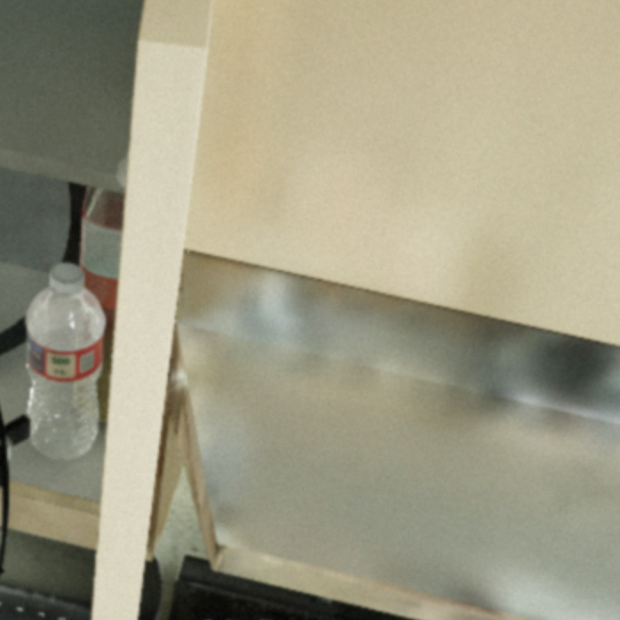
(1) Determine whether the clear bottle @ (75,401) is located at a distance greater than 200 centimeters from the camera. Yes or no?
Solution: No
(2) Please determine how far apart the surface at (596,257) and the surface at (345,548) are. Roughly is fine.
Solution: Around 25 centimeters
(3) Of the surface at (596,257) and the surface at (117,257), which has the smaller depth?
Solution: The surface at (596,257)
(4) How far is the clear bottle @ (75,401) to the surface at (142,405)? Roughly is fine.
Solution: Around 67 centimeters
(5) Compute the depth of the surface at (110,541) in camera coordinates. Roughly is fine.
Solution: Around 49 centimeters
